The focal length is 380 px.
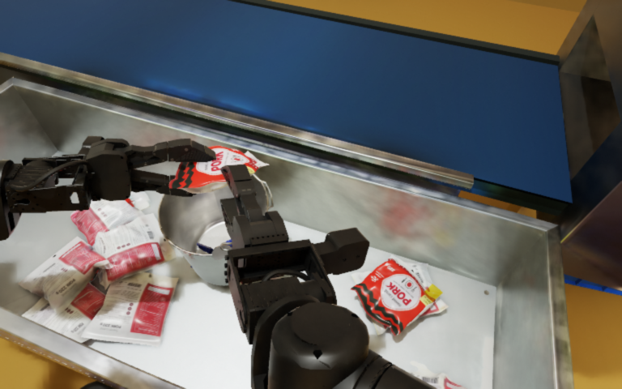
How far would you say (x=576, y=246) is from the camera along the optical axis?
2.213 ft

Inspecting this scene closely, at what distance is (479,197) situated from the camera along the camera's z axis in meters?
1.730

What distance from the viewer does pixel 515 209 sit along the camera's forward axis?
1.172m

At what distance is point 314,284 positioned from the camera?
38.8cm

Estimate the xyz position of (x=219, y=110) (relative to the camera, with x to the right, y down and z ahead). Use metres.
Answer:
(-0.197, -0.180, 0.810)

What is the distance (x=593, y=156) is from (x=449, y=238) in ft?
0.969

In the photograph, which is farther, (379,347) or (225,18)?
(225,18)

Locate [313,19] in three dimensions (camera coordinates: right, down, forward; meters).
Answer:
(0.006, -0.501, 1.085)

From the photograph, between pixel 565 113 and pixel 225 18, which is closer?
pixel 565 113

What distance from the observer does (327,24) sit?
106.9 cm

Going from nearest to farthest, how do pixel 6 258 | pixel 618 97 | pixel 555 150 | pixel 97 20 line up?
pixel 618 97 < pixel 555 150 < pixel 6 258 < pixel 97 20

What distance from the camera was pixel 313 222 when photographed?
93.6cm

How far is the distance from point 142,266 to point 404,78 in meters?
0.763

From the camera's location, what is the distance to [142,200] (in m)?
1.007

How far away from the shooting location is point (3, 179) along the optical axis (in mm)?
507

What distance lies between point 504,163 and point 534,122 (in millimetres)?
165

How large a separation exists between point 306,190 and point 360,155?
0.170m

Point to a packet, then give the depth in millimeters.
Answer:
[138, 244], 896 millimeters
